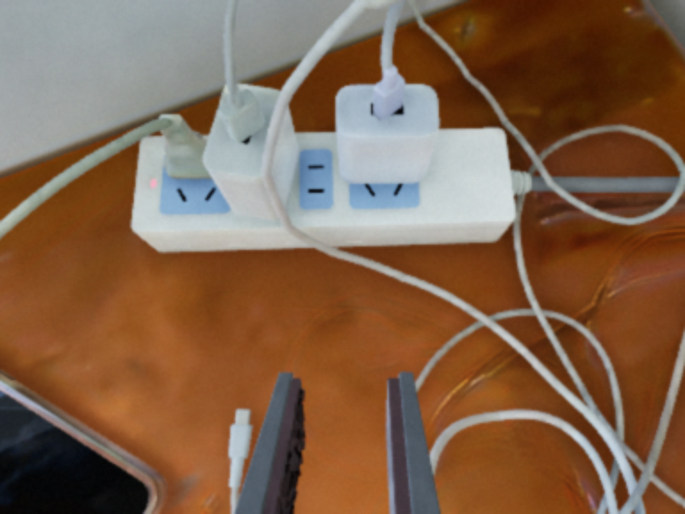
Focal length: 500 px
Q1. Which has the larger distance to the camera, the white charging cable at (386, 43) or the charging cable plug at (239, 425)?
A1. The charging cable plug.

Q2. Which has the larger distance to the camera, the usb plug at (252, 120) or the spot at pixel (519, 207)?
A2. The spot at pixel (519, 207).

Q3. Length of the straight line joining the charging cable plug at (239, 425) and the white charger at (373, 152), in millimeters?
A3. 139 mm.

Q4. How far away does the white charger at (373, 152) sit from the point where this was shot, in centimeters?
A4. 21.1 cm.

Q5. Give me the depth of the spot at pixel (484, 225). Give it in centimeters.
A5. 23.9 cm.

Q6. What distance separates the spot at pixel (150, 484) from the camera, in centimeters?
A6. 22.3 cm.

